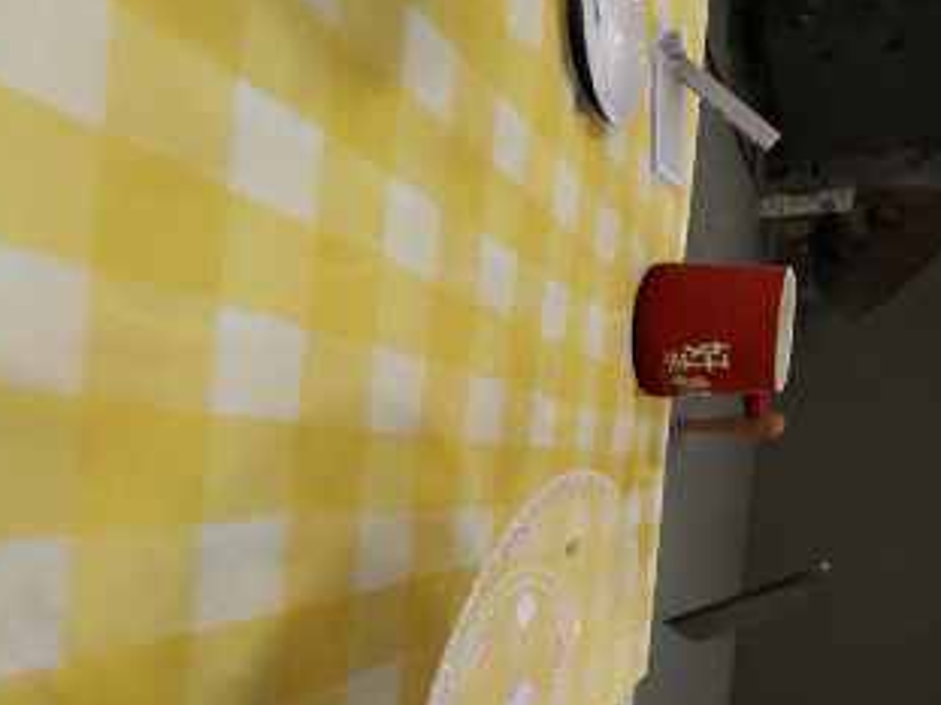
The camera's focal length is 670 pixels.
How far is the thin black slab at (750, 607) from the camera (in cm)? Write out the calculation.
Actual span ≈ 10.1 cm
Opposite edges: (678, 632), (831, 581)
Span in pixels = sqrt((831 - 678)^2 + (632 - 581)^2) = 161 px
Depth = focal length * actual span / span in pixels = 670 * 10.1 / 161 = 42.0 cm
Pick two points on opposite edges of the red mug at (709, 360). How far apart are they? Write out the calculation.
Actual span ≈ 11.6 cm
Opposite edges: (704, 432), (716, 263)
Span in pixels = sqrt((716 - 704)^2 + (432 - 263)^2) = 169 px
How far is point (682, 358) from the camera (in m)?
0.415
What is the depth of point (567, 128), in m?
0.317
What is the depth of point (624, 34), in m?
0.356
